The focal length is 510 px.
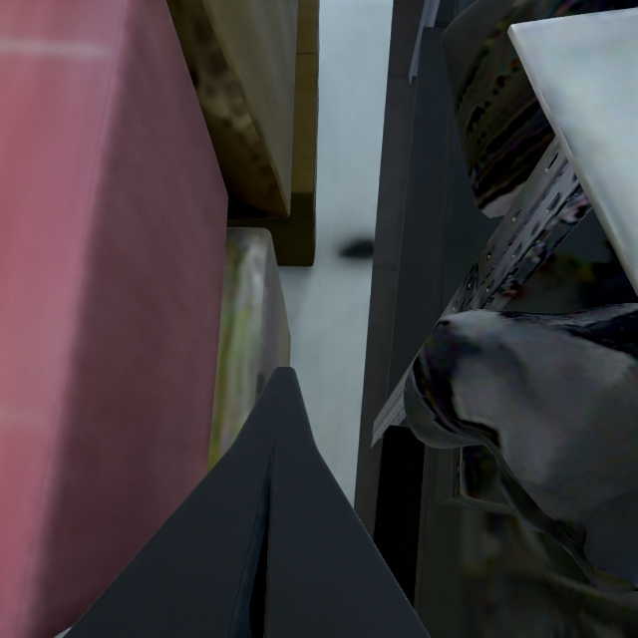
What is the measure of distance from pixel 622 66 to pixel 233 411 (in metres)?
0.168

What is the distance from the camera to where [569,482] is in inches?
12.08

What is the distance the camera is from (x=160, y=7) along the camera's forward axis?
12.7 cm

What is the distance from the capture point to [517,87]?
0.346m

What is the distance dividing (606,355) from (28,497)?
32.8cm

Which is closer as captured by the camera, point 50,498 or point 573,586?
point 50,498

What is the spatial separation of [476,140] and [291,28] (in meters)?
0.164

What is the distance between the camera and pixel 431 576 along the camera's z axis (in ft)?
1.492

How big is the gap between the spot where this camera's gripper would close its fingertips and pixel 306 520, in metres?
0.056

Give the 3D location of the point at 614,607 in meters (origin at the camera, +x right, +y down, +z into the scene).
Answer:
(0.201, 0.197, 0.350)

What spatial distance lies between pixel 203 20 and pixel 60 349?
0.107m

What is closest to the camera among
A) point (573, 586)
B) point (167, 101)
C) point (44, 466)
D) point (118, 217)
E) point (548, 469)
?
point (44, 466)

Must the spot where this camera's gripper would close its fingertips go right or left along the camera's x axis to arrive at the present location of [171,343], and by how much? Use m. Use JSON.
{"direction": "left", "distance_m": 0.033}

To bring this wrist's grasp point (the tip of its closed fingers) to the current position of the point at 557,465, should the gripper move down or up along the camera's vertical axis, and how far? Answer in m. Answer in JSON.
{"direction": "down", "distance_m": 0.068}

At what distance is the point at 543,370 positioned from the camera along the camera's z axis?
308 mm

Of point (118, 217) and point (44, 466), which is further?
point (118, 217)

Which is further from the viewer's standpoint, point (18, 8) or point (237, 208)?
point (237, 208)

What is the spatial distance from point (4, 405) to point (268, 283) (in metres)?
0.147

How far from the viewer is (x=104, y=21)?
10.3cm

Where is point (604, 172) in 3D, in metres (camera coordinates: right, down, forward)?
(0.073, -0.037, 0.131)

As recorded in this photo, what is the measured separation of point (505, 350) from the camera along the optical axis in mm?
313

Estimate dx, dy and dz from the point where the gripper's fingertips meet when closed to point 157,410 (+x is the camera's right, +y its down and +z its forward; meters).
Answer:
(-0.033, 0.008, 0.002)

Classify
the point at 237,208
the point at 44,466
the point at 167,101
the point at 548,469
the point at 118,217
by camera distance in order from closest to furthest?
the point at 44,466 → the point at 118,217 → the point at 167,101 → the point at 237,208 → the point at 548,469

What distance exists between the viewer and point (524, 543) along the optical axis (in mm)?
466

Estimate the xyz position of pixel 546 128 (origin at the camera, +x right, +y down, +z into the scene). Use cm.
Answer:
(14.6, -12.2, 32.9)

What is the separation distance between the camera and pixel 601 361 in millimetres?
314

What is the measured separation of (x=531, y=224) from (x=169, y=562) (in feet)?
0.937
